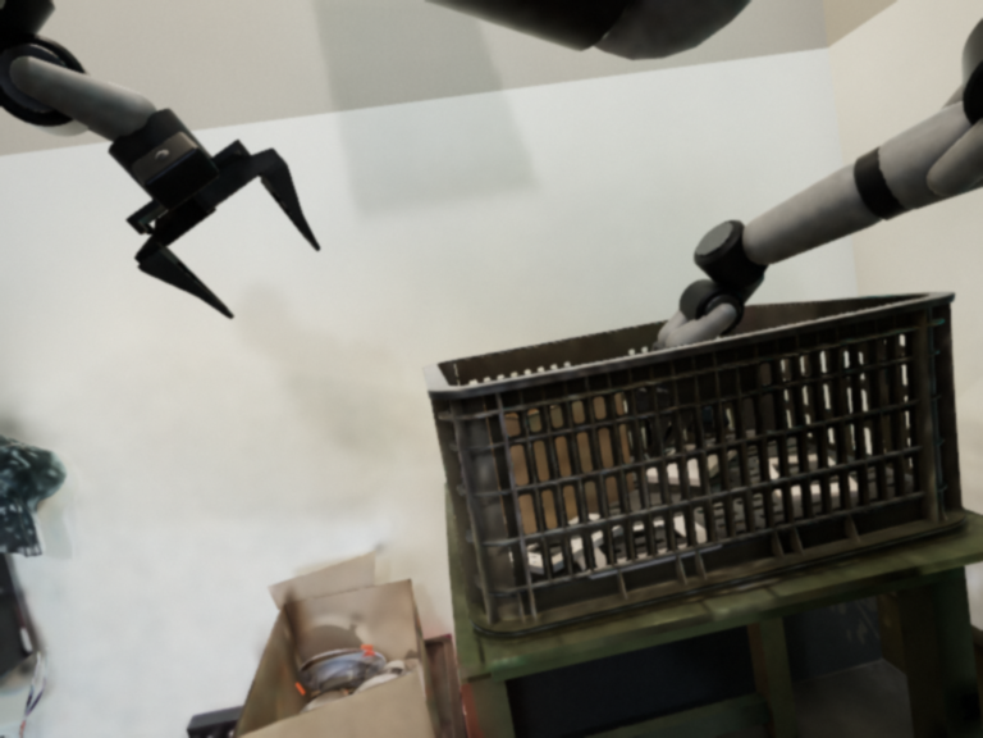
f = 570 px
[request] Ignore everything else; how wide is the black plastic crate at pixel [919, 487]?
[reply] around 8.1 in
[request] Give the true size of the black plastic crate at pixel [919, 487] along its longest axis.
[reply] around 18.0 in
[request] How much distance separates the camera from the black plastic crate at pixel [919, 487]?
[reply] around 19.9 in
